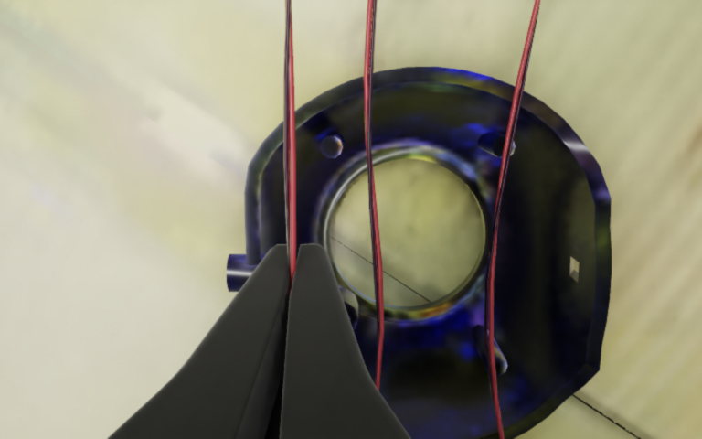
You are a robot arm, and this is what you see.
> What's the distance to point (80,208) from the camera position?
That's 139 mm.
> Identify whichever of point (311,277) and point (687,387) lies farther from the camera.
Farther: point (687,387)
> So how far away from us is point (388,370) in this picture?
It's roughly 133 mm from the lens.
> Is point (519,304) nearer to the camera than point (314,361), or the other way round?
Point (314,361) is closer.
> Does point (97,26) sit beyond the 200 mm mark from the camera?
No.
> Measure the straight-line distance from point (687,387) to point (388,370).
My estimate is 69 mm.
